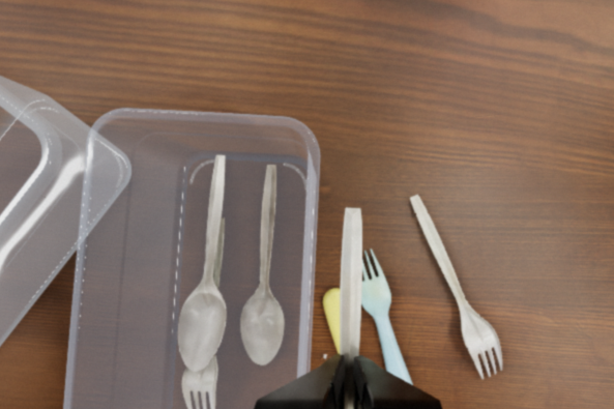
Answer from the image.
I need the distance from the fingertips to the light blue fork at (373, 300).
0.109 m

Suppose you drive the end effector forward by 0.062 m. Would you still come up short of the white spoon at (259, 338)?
yes

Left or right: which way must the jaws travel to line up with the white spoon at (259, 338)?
left

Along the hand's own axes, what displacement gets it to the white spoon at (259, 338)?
left 0.073 m, then down 0.038 m, then forward 0.098 m

